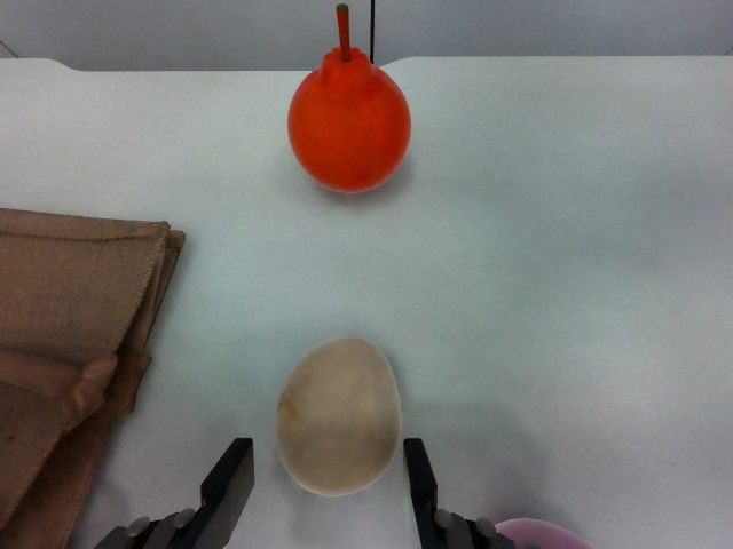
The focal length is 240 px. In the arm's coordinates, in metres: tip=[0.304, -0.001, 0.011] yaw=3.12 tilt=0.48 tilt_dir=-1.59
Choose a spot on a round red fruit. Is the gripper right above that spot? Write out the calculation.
Round red fruit: pixel (363, 108)
Going straight down, the gripper lands at: (340, 436)
Error right in the picture ≈ 0.012 m
Error up in the picture ≈ 0.166 m
Picture right, in the arm's axes = (cos(yaw), sin(yaw)) = (cos(3.12), sin(3.12)) = (-1.000, 0.022)
Picture up, in the arm's axes = (-sin(yaw), cos(yaw)) = (-0.022, -1.000)
Move = error right × picture right + error up × picture up = 0.012 × (-1.000, 0.022) + 0.166 × (-0.022, -1.000) = (-0.016, -0.166) m
Goal = tip + move = (0.304, -0.001) + (-0.016, -0.166) = (0.288, -0.167) m
Distance to move = √((-0.016)² + (-0.166)²) = 0.167 m
Lined up (within 0.02 m)? 0.167 ≥ 0.02, so no
